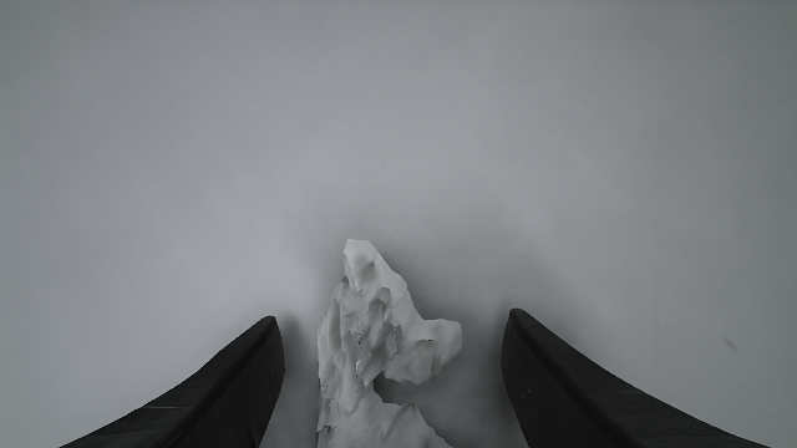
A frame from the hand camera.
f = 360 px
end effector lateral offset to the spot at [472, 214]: 0.031 m to the right.
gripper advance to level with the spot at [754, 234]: 0.035 m.
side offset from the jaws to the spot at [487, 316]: 0.034 m to the right.
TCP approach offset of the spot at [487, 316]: 0.016 m.
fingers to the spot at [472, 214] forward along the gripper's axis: 0.037 m.
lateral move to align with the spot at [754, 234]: 0.145 m to the right.
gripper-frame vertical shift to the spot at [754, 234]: 0.024 m up.
